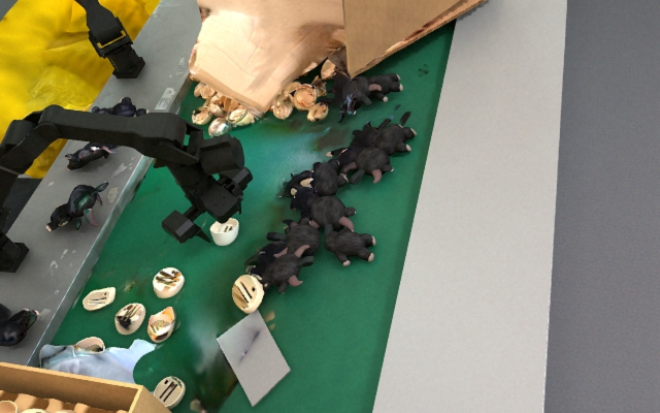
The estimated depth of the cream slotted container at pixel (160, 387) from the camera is 1.10 metres.
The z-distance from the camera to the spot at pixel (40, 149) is 1.08 metres.
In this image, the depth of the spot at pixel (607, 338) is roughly 1.66 metres.
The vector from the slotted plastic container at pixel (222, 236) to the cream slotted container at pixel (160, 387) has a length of 0.31 metres.
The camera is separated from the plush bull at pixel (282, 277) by 1.14 metres.
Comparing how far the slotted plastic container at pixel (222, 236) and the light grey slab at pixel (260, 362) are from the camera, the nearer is the light grey slab.
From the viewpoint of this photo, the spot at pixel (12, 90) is 2.09 metres away.
